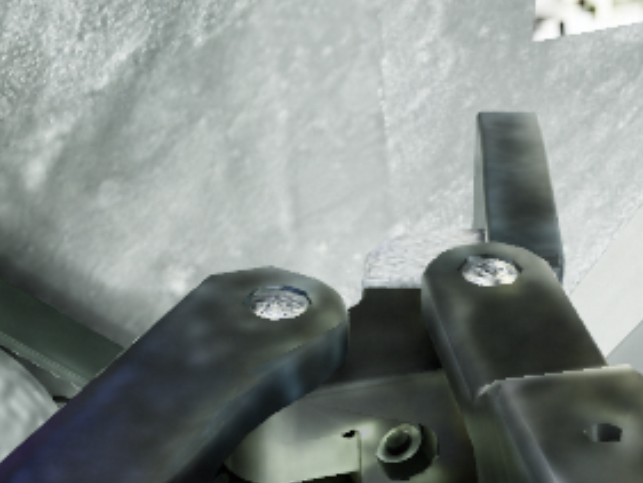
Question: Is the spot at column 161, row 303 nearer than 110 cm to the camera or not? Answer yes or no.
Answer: yes

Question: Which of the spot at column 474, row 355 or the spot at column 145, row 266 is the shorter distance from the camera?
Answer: Checking the spot at column 474, row 355 against the spot at column 145, row 266, the one with less depth is the spot at column 474, row 355.

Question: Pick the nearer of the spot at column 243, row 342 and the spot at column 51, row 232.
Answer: Checking the spot at column 243, row 342 against the spot at column 51, row 232, the one with less depth is the spot at column 243, row 342.

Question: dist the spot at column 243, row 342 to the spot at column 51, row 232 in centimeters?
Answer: Taking depth into account, the spot at column 243, row 342 and the spot at column 51, row 232 are 39.2 cm apart.

